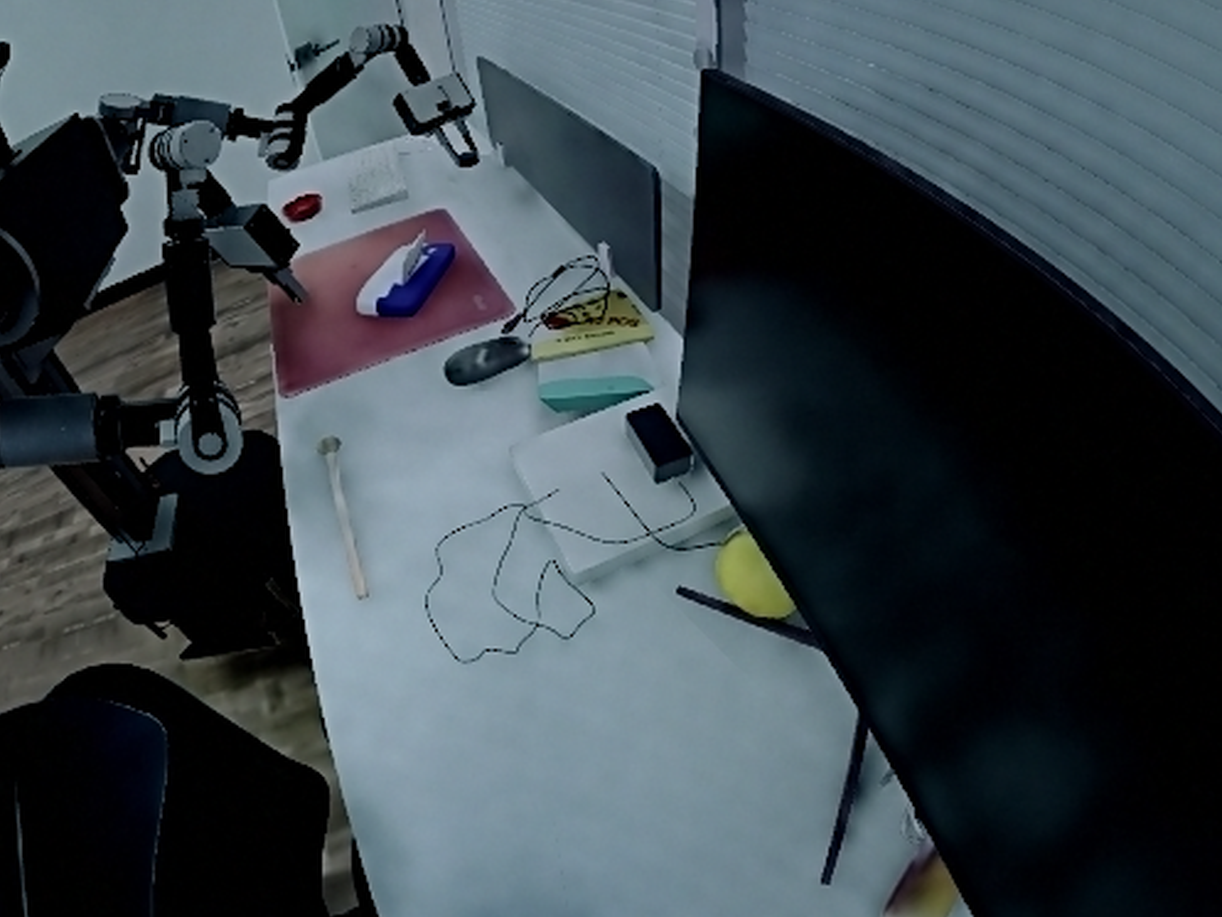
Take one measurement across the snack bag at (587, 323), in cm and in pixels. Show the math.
True size ~ 16.8 cm
Edges: (531, 335), (641, 313)
Size in pixels = sqrt((641 - 531)**2 + (335 - 313)**2) = 112 px
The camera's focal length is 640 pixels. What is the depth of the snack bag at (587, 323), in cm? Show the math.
Depth = focal length * true size / size in pixels = 640 * 16.8 / 112 = 96.0 cm
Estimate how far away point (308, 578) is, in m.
0.691
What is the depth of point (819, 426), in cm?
40.5
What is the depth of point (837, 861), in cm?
40.6
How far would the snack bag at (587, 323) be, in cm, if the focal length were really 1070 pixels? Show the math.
Depth = focal length * true size / size in pixels = 1070 * 16.8 / 112 = 160.5 cm
